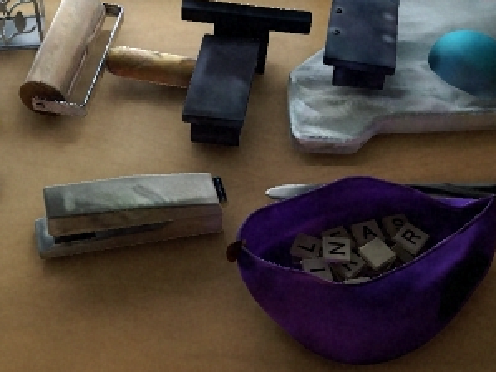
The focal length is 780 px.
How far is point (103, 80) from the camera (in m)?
0.68
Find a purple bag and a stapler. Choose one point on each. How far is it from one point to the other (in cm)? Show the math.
Purple bag: at (425, 308), depth ≈ 51.3 cm
Stapler: at (166, 198), depth ≈ 55.4 cm
Difference across the image ≈ 18.2 cm
Depth difference = 55.4 - 51.3 = 4.1 cm
Total distance = √(difference across the image² + depth difference²) = √(18.2² + 4.1²) = 18.7 cm
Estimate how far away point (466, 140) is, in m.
0.63
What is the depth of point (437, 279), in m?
0.52
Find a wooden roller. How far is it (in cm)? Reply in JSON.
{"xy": [55, 53], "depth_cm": 64.9}
